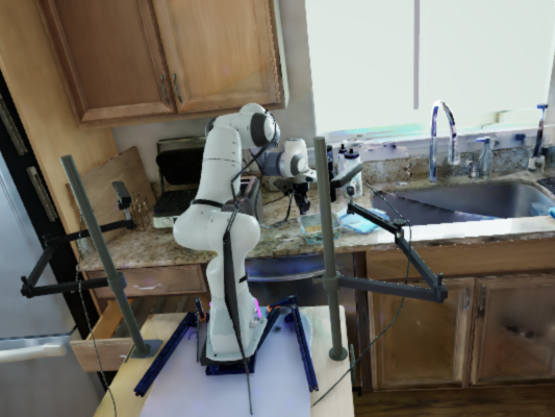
**Is distance camera to the sink cabinet door seen at (526, 334) smaller than 3 m? (Y/N)**
Y

**Distance of the spot at pixel (19, 27) from the lens? Measure in m.**
approximately 1.52 m

**What's the depth of the spot at pixel (106, 328) in this frame? Measure in m.**
approximately 1.78 m

**What's the distance from my viewpoint to the spot at pixel (6, 7)? Measure in m.**
approximately 1.46 m

**For this image, determine the depth of the spot at pixel (504, 351). Measure in m.**
approximately 1.80 m

**Report the point-to-point distance between the spot at pixel (192, 177) and the spot at pixel (6, 7). Measure in m.**
approximately 0.99 m

**i need the depth for the spot at pixel (192, 177)
Measure in m.**
approximately 2.12 m

**how far away is the spot at pixel (221, 336) from the camera in this shot
Measure in m.**
approximately 1.18 m

